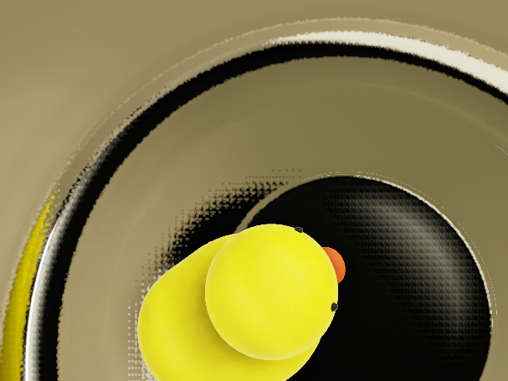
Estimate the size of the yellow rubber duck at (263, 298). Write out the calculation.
Real span ≈ 4.6 cm
Edge pixels: (154, 377), (333, 249)
Span in the image = √((333 - 154)² + (377 - 249)²) = 220 px
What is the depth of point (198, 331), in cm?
6.9
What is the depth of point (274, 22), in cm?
11.7
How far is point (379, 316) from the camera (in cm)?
9.6
